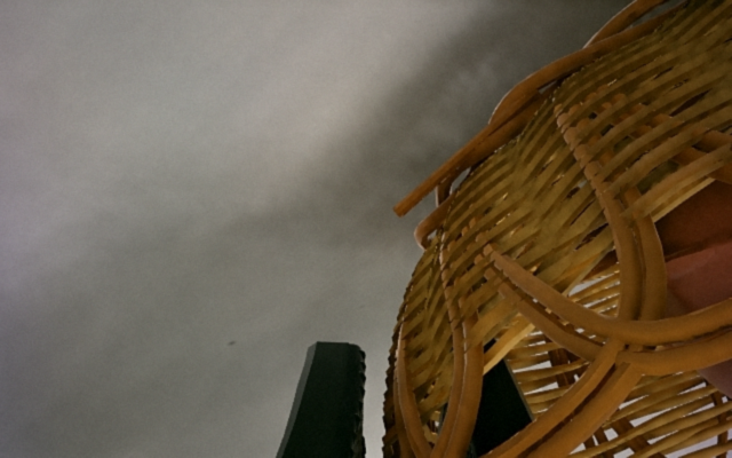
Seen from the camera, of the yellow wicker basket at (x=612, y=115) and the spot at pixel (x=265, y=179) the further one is the spot at pixel (x=265, y=179).
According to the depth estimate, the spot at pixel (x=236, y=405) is 17.9 cm from the camera.
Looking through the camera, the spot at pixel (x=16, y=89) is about 9.5 cm away.
